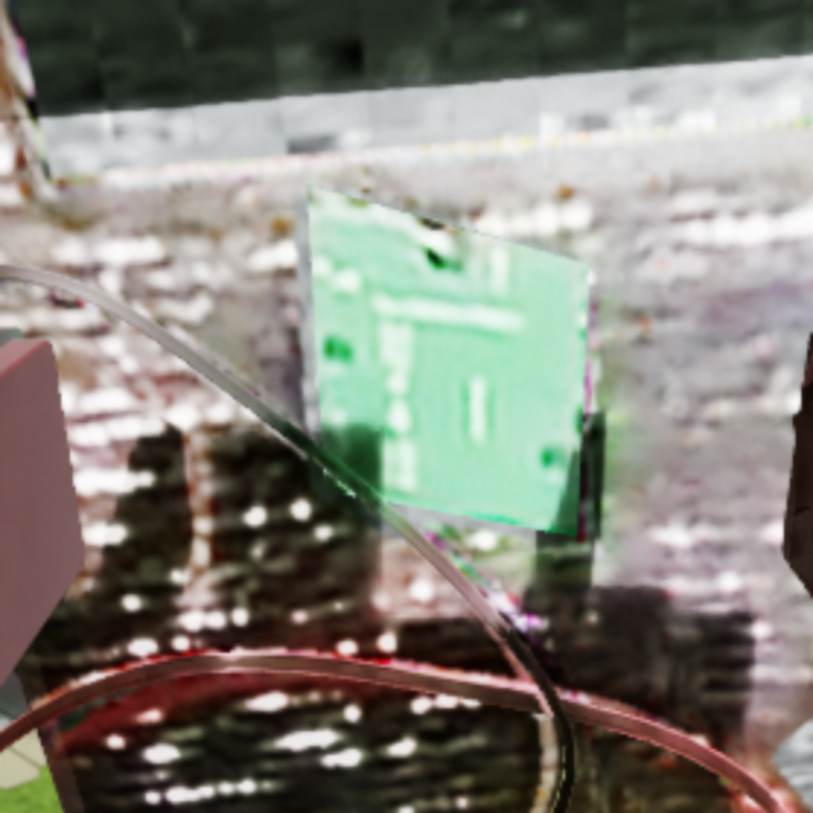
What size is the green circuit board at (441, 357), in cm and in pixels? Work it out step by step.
Physical size ≈ 4.6 cm
Endpoints: (435, 509), (448, 224)
Apparent size = sqrt((448 - 435)^2 + (509 - 224)^2) = 285 px
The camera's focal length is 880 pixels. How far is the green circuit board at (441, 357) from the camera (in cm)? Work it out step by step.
Distance from the camera = focal length * physical size / apparent size = 880 * 4.6 / 285 = 14.2 cm
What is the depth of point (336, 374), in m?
0.14
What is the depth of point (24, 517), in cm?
6.7
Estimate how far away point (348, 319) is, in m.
0.13
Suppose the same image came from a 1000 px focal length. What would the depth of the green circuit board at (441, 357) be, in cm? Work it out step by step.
Distance from the camera = focal length * physical size / apparent size = 1000 * 4.6 / 285 = 16.1 cm
